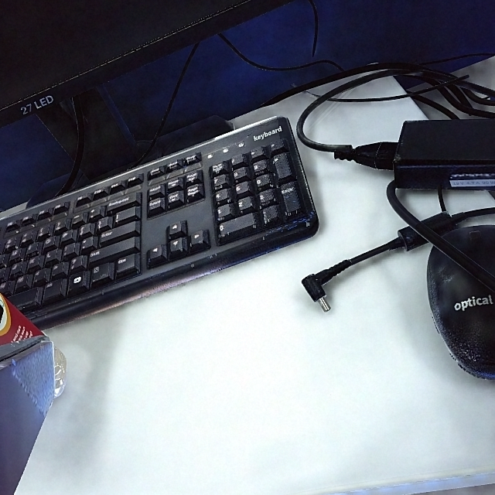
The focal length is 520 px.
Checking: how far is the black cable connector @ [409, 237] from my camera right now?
359 millimeters.

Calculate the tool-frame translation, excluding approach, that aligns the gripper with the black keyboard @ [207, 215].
43 millimeters left, 27 millimeters down.

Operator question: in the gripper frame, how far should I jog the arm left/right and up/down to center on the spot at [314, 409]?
31 millimeters right, 117 millimeters down.

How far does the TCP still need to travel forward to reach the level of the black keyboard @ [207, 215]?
352 millimeters.

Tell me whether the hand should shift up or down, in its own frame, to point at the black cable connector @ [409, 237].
Down.

